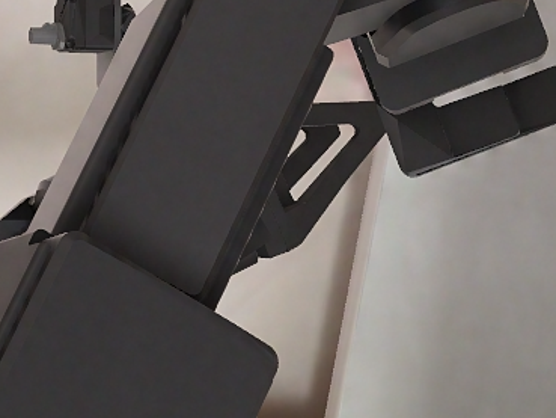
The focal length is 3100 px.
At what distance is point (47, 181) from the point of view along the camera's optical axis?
1.358 m

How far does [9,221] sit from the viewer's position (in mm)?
1327

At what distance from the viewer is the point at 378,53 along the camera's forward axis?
42.27 inches

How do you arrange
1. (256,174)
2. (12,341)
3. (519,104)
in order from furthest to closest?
1. (519,104)
2. (256,174)
3. (12,341)

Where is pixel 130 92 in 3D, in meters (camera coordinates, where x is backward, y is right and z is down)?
(-0.968, -0.046, -0.036)

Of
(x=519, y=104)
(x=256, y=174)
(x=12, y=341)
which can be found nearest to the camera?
(x=12, y=341)

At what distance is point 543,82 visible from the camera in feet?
3.770

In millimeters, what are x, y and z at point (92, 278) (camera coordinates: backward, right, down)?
(-914, -55, 20)

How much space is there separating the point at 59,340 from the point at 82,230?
0.167 feet

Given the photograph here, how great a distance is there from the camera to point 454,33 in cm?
107.7

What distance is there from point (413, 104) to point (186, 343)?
0.226 metres

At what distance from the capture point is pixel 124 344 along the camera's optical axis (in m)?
0.916

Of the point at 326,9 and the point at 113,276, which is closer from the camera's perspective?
the point at 113,276

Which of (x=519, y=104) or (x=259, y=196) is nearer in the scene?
(x=259, y=196)

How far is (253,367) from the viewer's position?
3.065ft

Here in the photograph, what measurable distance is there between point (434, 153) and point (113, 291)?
25.0 centimetres

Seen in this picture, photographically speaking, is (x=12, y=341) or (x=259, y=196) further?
(x=259, y=196)

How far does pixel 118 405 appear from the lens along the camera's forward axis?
2.995 ft

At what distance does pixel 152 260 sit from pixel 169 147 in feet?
0.119

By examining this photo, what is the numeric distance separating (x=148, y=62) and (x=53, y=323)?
0.105 metres

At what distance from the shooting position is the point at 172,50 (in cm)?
96.7

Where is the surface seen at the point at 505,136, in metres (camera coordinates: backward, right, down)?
(-1.142, 0.084, -0.027)

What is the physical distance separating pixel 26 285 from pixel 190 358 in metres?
0.054
